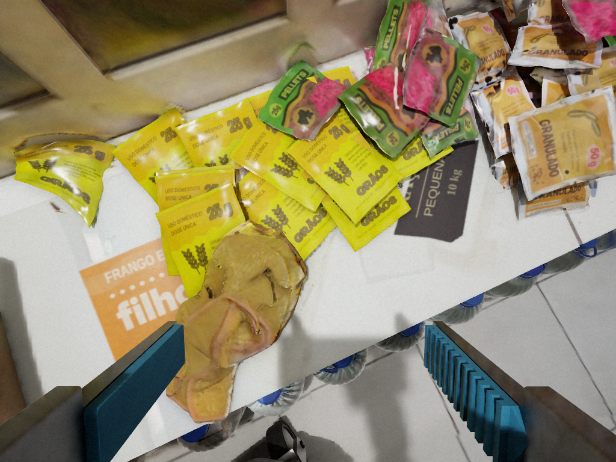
tool tip to the golden-tan packet at (565,141), distance please
Answer in a sentence.

The gap from the gripper tips to the golden-tan packet at (565,141) is around 35.5 cm.

Figure out the three-component gripper-frame offset to the yellow packet at (344,166). Answer in a sentence.

The hand-frame displacement from the fingertips to the yellow packet at (344,166) is 3.8 cm right, 8.9 cm up and 20.6 cm forward.

In the gripper's frame of reference, is point (275,176) up or down from the jaws' axis, and how much? Answer in a sentence.

In the end effector frame, the vertical misalignment between the approach axis and point (275,176) is 7.9 cm up.

Tell me the end-effector-frame translation to point (70,381). Answer in a sentence.

The fingertips will meet point (70,381) after a gripper-frame move of 23.0 cm left, 12.1 cm down and 17.1 cm forward.

Determine the displacement, expressed in the gripper frame, that brings the fingertips to point (85,347). Answer in a sentence.

Getting the fingertips onto point (85,347) requires moving 21.9 cm left, 9.0 cm down and 17.8 cm forward.

How much reach is still needed along the approach axis to get level with the brown cloth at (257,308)? Answer in a sentence.

The approach-axis offset between the TCP and the brown cloth is 16.4 cm.

how far sideways is the brown cloth from the tool tip
Answer in a sentence.

The left/right gap between the gripper fingers and the brown cloth measures 4.6 cm left.

